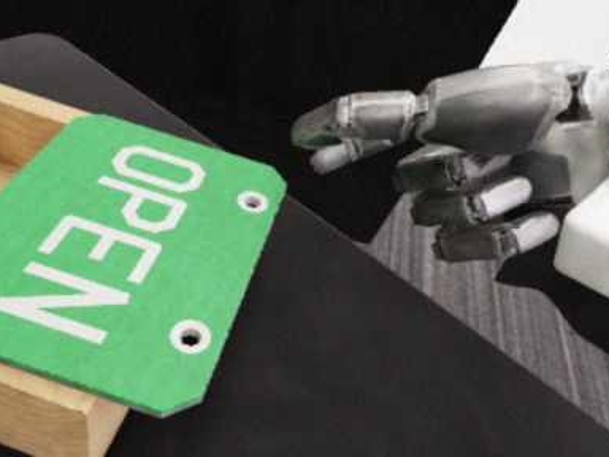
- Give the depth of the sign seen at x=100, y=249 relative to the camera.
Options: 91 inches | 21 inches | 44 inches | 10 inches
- 10 inches
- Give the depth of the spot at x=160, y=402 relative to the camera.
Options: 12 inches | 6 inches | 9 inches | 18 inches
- 9 inches
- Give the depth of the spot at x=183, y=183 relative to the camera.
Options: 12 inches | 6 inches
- 12 inches
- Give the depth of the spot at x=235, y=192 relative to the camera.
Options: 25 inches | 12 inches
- 12 inches
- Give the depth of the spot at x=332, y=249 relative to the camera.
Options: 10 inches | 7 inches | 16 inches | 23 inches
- 16 inches
